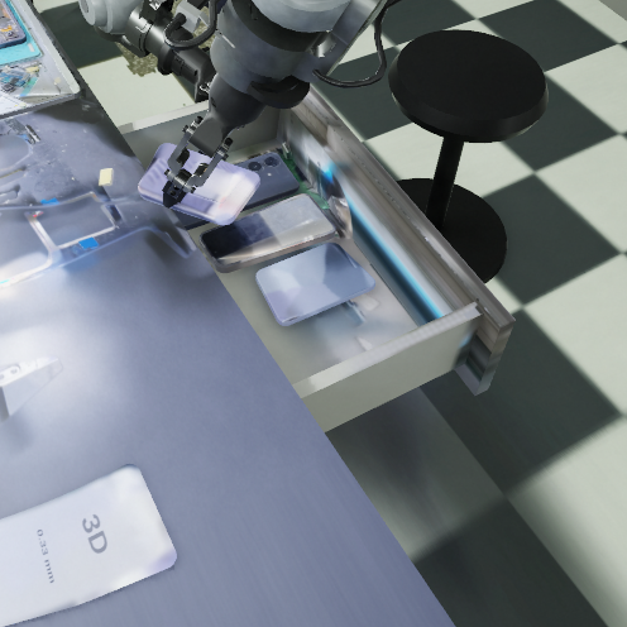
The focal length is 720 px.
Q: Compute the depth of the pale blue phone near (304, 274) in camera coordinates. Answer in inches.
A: Roughly 34.3 in.
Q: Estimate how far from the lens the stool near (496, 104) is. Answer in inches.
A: 57.7 in, roughly.
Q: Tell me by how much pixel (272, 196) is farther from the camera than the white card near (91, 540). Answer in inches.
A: About 15.3 in.
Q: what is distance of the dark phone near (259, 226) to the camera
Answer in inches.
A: The dark phone near (259, 226) sits about 35.9 in away.
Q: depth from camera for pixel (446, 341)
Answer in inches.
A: 29.7 in.
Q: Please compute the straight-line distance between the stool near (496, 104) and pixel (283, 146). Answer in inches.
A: About 25.7 in apart.
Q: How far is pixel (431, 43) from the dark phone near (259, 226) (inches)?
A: Looks like 35.2 in.
